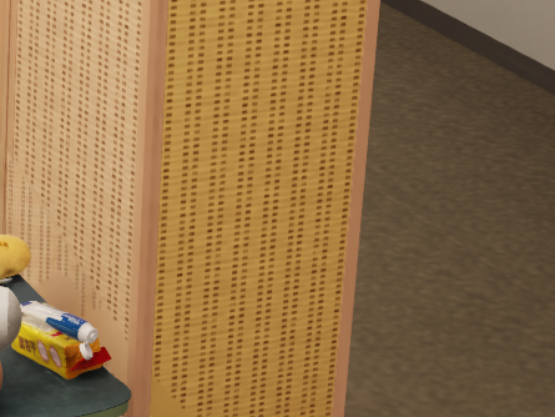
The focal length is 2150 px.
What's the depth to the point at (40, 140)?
4.43 m.
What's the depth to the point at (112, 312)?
4.36 m.
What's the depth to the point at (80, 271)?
4.41 m.
